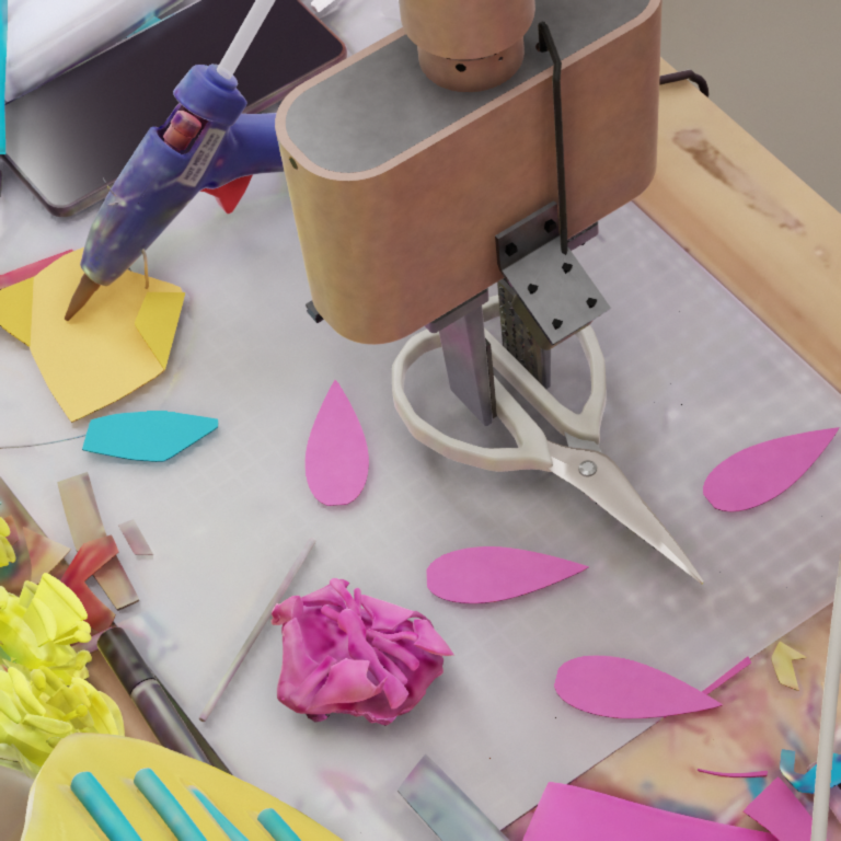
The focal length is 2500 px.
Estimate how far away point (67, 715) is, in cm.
88.1
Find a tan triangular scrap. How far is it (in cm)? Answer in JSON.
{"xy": [43, 557], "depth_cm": 102.0}
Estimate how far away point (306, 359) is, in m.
1.07
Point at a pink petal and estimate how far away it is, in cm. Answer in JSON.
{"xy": [757, 462], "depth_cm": 101.8}
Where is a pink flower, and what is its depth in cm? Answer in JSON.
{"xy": [389, 669], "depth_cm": 94.1}
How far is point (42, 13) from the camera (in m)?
1.17
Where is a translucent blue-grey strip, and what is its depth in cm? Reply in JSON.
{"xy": [458, 822], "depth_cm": 93.3}
